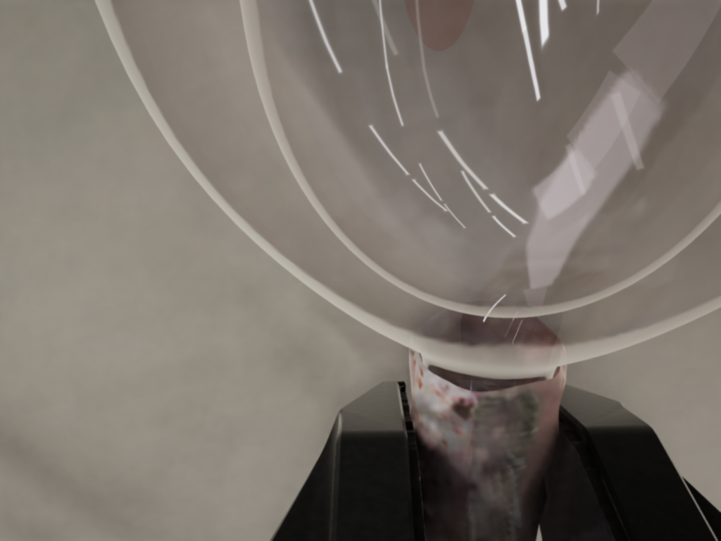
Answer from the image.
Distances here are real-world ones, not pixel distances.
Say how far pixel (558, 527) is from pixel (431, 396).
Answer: about 24 millimeters
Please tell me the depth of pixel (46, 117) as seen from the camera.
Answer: about 92 millimeters
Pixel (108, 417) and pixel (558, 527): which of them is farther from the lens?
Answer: pixel (108, 417)
